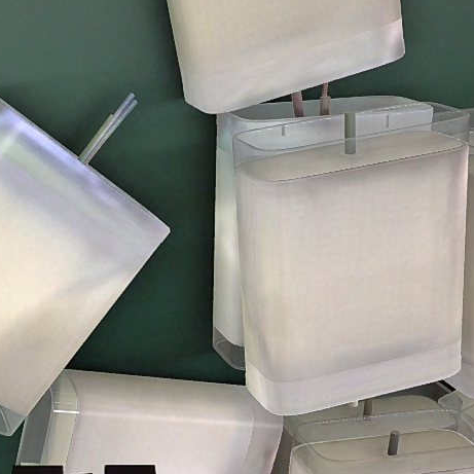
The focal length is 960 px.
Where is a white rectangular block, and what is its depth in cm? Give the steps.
Position in the image: (311, 296)
Edge pixels: (349, 111), (366, 397)
Size in the image = sqrt((366 - 349)^2 + (397 - 111)^2) = 287 px
Actual size ≈ 5.3 cm
Distance from the camera = focal length * actual size / size in the image = 960 * 5.3 / 287 = 17.7 cm
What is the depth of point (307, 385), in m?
0.177
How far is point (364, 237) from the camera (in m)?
0.169
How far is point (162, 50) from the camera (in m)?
0.184
